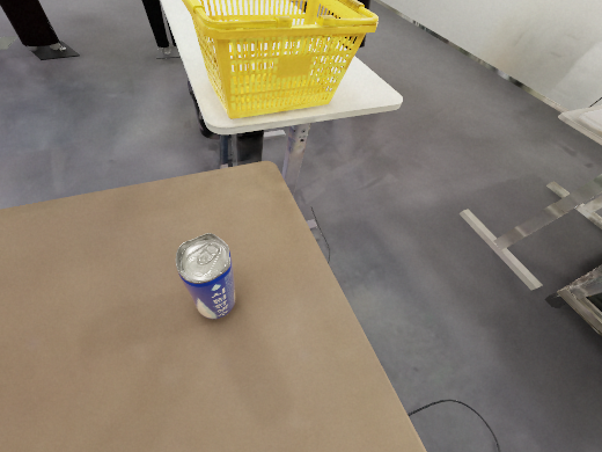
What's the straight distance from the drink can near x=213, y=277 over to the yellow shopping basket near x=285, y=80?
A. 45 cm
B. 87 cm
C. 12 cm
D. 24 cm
A. 45 cm
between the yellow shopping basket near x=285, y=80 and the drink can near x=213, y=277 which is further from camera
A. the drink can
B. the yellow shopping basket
B. the yellow shopping basket
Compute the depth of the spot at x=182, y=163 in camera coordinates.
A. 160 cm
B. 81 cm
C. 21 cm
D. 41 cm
A. 160 cm
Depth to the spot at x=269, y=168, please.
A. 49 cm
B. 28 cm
A. 49 cm
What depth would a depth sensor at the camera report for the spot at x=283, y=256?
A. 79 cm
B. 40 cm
B. 40 cm
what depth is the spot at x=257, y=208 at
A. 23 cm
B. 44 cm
B. 44 cm
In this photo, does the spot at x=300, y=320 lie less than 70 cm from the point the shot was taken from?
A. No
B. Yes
B. Yes
